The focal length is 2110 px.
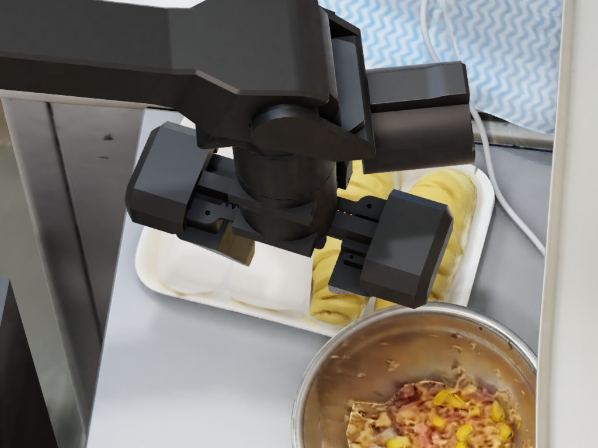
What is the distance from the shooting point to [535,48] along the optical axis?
4.622 ft

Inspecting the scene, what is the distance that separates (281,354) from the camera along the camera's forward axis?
1396 mm

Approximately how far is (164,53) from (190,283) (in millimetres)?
383

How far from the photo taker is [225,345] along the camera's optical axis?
1.398m

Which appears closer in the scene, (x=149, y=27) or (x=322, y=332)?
(x=149, y=27)

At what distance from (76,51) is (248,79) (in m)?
0.087

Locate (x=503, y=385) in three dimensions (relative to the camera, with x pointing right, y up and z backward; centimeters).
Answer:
(13.0, -10.3, -134.3)

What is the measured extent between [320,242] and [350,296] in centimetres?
16.2

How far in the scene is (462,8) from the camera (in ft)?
4.662

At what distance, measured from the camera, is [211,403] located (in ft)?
4.530

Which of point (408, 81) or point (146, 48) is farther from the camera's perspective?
point (408, 81)

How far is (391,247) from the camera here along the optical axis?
120.8cm

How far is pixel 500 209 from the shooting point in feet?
4.734

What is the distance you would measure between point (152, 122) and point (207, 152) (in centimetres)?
23.8

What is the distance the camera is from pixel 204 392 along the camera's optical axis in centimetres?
138.4

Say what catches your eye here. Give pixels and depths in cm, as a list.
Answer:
- cord [487,151]: 142.8 cm

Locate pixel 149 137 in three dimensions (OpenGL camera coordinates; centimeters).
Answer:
(-8.9, 5.1, -125.0)

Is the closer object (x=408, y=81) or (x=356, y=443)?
(x=408, y=81)
